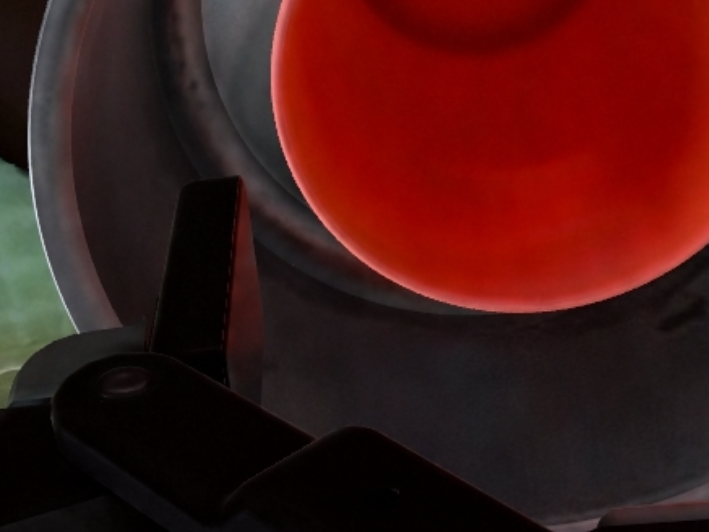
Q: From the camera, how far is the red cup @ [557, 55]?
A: 28.0 cm
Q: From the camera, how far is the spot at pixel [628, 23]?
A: 26.6 cm
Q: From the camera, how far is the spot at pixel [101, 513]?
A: 11.2 cm
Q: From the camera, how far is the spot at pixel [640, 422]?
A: 27.7 cm
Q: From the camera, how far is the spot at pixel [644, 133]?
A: 24.5 cm
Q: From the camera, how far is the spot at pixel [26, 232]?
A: 30.3 cm
